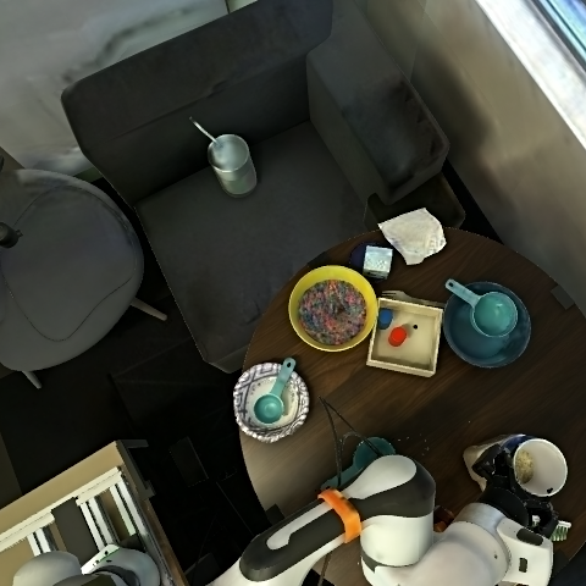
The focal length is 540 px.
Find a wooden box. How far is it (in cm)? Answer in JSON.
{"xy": [408, 357], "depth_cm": 111.8}
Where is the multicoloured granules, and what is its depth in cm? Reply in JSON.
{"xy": [337, 309], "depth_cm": 112.0}
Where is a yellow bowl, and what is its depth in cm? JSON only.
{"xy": [331, 275], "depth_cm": 112.7}
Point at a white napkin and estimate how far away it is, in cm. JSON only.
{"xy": [416, 227], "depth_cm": 119.0}
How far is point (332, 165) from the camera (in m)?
2.028
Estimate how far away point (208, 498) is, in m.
1.947
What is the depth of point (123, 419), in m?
2.141
